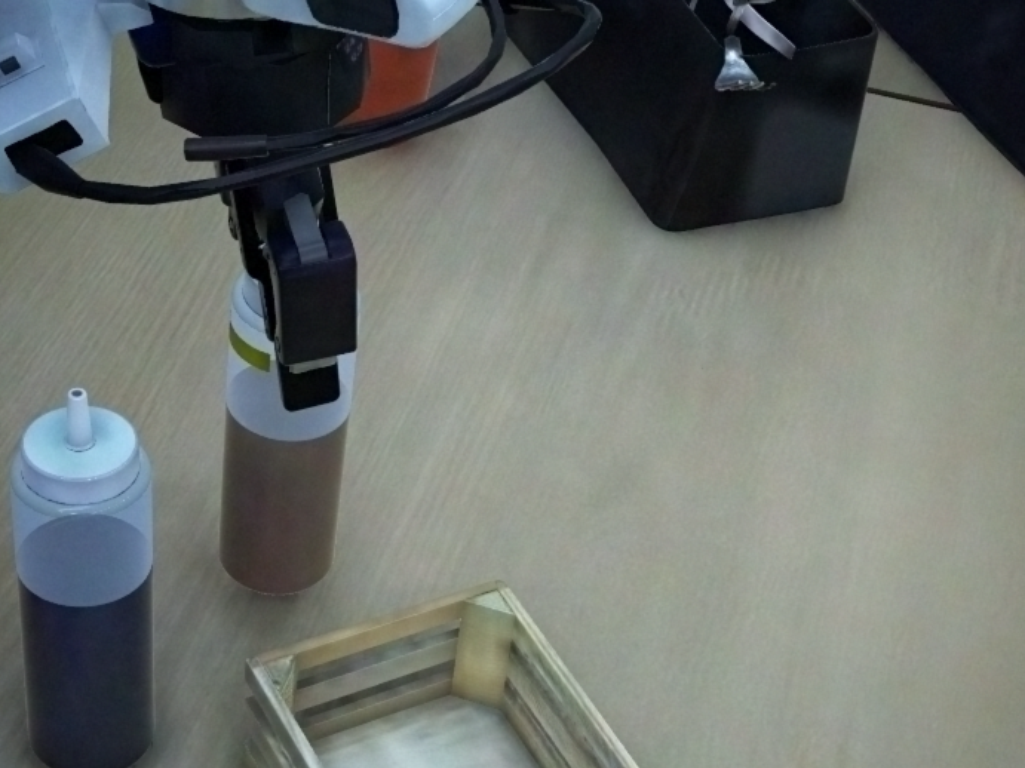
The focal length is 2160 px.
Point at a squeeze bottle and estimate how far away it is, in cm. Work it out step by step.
Pixel: (97, 727)
Edges: (19, 614), (152, 611)
Apparent span = √((152 - 19)² + (614 - 611)²) = 133 px
True span ≈ 4.7 cm
Distance from the camera = focal length × true span / apparent span = 2160 × 4.7 / 133 = 76.3 cm
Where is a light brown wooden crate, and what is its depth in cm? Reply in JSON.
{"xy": [494, 762], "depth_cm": 85.3}
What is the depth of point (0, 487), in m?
0.947
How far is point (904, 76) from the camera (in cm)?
130.7
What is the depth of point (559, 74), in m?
1.236
